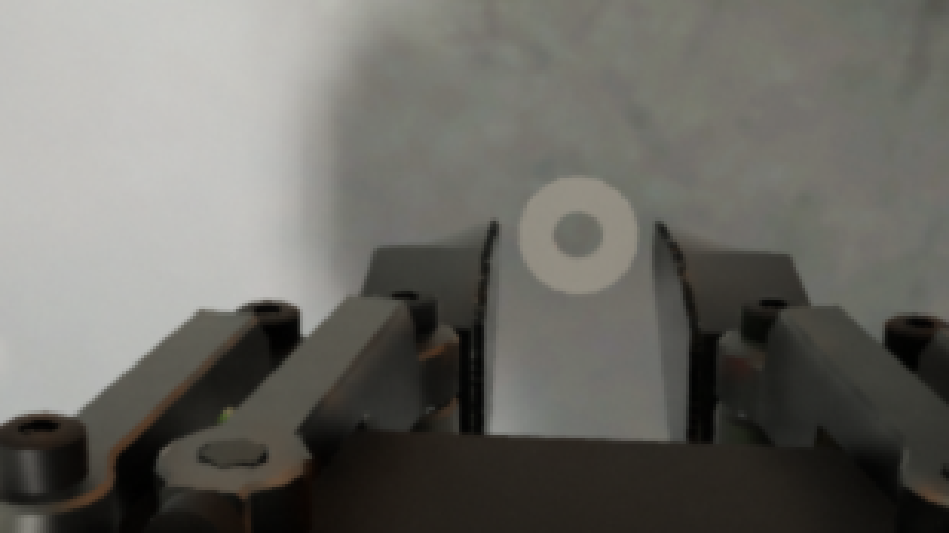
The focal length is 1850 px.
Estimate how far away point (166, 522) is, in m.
0.122
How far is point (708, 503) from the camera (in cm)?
13.8
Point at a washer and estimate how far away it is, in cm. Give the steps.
Position in the image: (619, 219)
Opposite edges: (578, 177), (578, 293)
Size in pixels = 293 − 177 = 116 px
Real size ≈ 1.6 cm
Depth = focal length × real size / size in pixels = 1850 × 1.6 / 116 = 25.5 cm
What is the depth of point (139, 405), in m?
0.139
